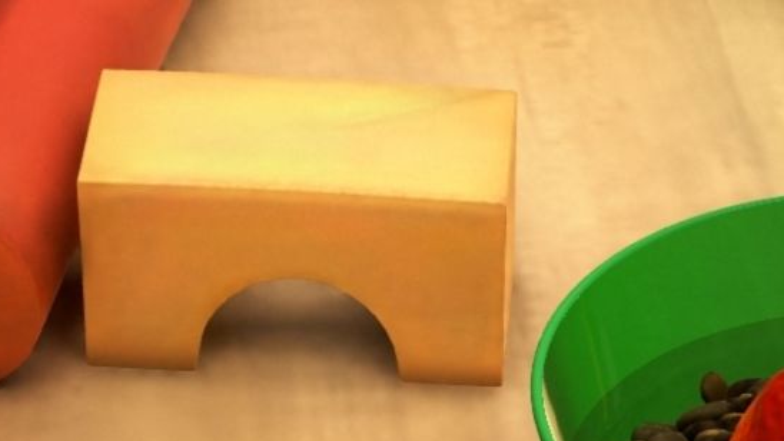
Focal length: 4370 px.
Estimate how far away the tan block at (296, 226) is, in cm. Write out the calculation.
Actual size ≈ 7.6 cm
Opposite edges: (78, 215), (514, 238)
Size in the image = sqrt((514 - 78)^2 + (238 - 215)^2) = 437 px
Depth = focal length * actual size / size in the image = 4370 * 7.6 / 437 = 76.0 cm
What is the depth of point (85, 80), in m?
0.794
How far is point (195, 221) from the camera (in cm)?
75.7
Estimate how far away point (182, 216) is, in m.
0.757
